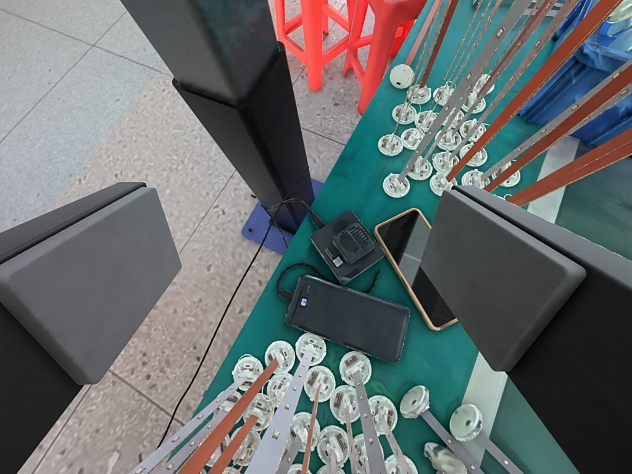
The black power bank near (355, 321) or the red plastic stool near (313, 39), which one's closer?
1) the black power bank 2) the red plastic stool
1)
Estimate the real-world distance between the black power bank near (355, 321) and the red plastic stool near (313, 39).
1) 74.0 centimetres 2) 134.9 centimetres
2)
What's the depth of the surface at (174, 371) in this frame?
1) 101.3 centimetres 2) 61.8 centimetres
1)
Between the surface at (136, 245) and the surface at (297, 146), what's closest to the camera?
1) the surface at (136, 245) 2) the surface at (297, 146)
1)
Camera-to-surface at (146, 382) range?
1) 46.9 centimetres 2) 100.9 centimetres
2)
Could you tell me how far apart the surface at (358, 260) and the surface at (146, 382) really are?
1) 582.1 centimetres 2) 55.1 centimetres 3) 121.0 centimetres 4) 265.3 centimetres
3)
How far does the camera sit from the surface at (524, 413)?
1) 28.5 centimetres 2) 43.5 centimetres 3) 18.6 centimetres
1)
